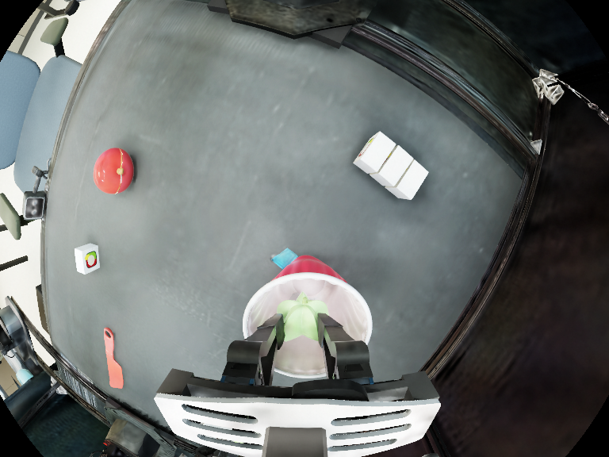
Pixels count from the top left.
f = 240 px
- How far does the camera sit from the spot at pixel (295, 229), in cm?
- The camera is 26.9 centimetres from the spot at pixel (295, 229).
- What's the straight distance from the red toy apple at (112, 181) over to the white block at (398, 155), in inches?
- About 12.5 inches.
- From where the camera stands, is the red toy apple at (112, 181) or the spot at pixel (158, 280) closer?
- Going with the red toy apple at (112, 181).
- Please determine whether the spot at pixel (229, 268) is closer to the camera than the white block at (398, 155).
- No.
